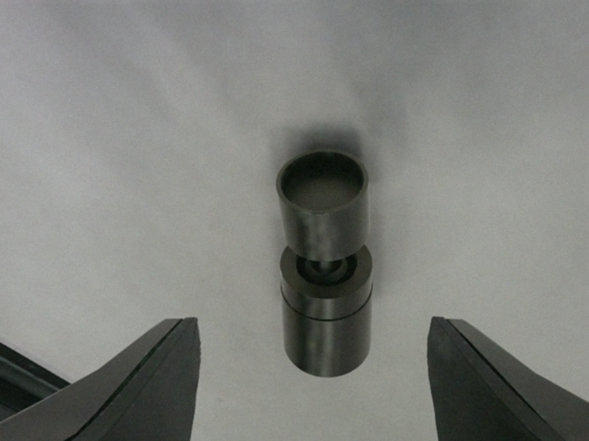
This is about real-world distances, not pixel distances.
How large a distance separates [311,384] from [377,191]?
0.108 m

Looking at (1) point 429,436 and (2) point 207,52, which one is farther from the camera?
(1) point 429,436

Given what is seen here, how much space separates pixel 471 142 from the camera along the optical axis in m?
0.182

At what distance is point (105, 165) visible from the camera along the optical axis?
0.187 metres

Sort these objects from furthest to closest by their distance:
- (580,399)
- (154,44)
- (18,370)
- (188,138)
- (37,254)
(18,370) > (37,254) > (188,138) > (154,44) > (580,399)

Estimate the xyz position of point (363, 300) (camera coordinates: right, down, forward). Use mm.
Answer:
(20, 23, 195)

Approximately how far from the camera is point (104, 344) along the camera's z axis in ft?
0.820

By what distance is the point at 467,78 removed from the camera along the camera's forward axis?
0.167 metres

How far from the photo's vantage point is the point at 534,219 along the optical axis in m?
0.204

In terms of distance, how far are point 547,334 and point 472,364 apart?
5.87 inches

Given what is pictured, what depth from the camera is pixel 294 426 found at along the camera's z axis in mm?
297

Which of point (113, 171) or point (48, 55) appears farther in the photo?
point (113, 171)

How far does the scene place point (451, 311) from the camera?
23.7 centimetres

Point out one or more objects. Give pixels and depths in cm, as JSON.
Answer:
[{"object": "dark cylindrical faucet fitting", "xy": [304, 190], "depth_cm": 17.9}]

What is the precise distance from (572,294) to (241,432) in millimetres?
153

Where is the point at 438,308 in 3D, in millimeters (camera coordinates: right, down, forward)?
(50, 31, 236)

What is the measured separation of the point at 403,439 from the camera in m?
0.308

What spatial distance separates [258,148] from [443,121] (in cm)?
4.9
